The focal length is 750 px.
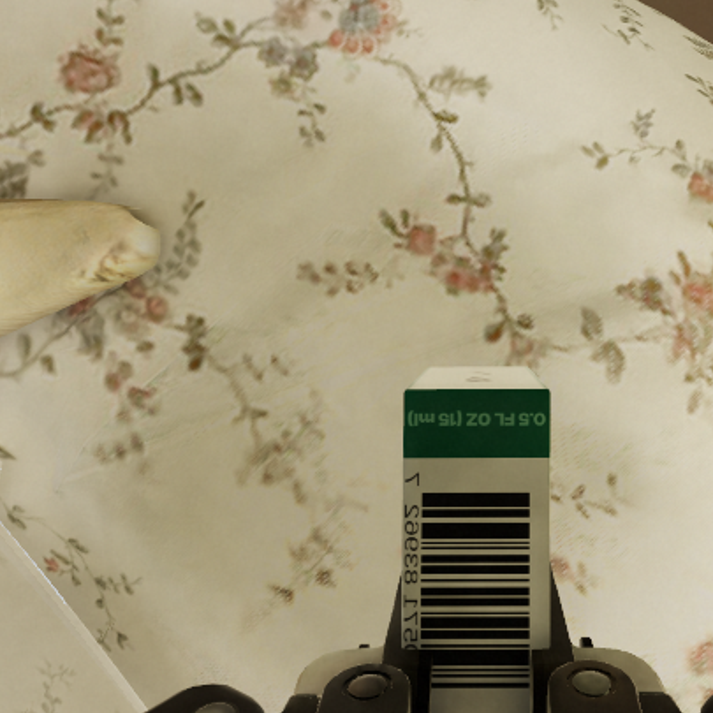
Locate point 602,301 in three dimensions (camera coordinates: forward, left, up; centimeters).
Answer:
(30.0, -10.2, 2.3)

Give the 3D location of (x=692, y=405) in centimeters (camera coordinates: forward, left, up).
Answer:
(29.5, -13.8, -2.0)

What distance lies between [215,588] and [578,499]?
159mm

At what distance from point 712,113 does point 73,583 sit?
0.351 meters

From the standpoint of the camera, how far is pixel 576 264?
0.301m

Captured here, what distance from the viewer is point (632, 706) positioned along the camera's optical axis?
9.2cm

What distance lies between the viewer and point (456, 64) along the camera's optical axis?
302mm

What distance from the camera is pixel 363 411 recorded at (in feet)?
1.055

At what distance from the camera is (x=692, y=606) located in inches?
11.87

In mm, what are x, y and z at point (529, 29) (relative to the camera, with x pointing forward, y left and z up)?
(303, -73, 140)

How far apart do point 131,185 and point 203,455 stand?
118mm

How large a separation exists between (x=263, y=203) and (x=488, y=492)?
0.235 metres

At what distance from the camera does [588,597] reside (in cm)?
31.3

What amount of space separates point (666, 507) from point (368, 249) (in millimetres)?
163

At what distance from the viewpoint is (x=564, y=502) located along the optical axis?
0.310 metres

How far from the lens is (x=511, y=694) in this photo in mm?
112

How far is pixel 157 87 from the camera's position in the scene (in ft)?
1.085
